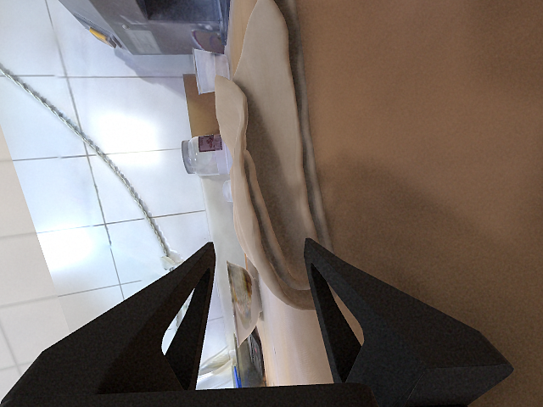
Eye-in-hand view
(1) Is the large folded sheet at pixel [261, 100] located more distant from the camera compared to the point at [458, 260]? Write 1 for yes and 0 for no.
Solution: 1
(2) Work out how much farther the point at [39, 252] lies from the camera than the metal machine at pixel [225, 8] does. Tell me briefly.
Solution: Roughly 0.212 metres farther from the camera.
(3) Which is the more faraway one, the point at [537, 287] or the point at [112, 3]? Answer in a sentence.
Solution: The more distant is the point at [112, 3].
(4) Out of the white bowl at pixel [245, 299] and the point at [495, 39], which one is the farther away? Tell me briefly.
Solution: The white bowl at pixel [245, 299], by depth.
(5) From this vantage point, how far off is the point at [151, 354]? Tell me briefly.
Solution: Close to 0.049 metres.
